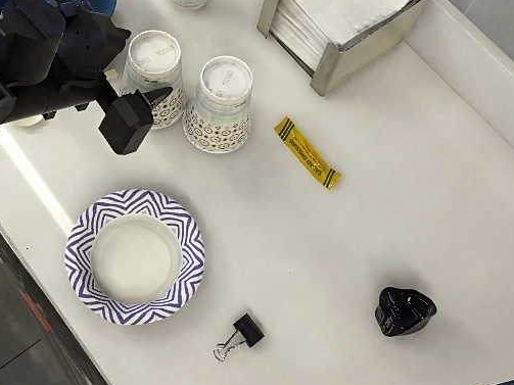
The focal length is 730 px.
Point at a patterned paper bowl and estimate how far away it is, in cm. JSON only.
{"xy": [133, 255], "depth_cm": 83.8}
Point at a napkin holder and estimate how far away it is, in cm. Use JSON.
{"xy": [352, 62], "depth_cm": 94.6}
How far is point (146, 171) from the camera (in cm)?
89.3
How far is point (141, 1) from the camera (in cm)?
101.5
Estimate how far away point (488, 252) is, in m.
0.906
